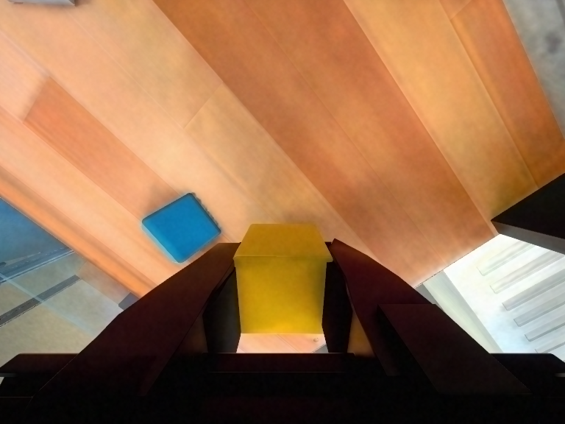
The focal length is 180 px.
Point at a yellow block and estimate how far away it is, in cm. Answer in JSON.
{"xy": [290, 252], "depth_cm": 5.3}
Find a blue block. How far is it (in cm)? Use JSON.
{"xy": [174, 221], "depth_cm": 9.2}
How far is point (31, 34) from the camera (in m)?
0.080
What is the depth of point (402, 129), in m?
0.089
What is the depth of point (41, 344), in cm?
88.3
